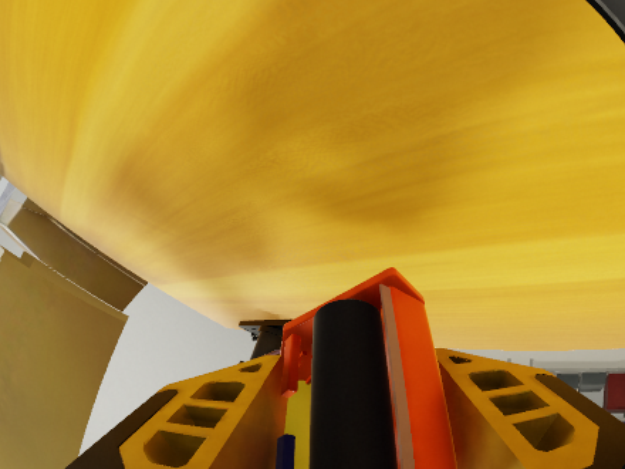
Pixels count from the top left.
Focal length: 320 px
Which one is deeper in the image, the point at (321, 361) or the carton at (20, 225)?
The carton at (20, 225) is further away.
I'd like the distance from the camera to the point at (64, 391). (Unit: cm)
Maybe 47.9 centimeters.
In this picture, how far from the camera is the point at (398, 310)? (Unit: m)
The point at (398, 310) sits about 0.074 meters away.
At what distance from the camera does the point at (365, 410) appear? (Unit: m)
Its depth is about 0.056 meters.
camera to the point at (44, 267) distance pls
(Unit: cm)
Depth: 51.3 centimeters.
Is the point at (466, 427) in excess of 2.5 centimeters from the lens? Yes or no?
Yes
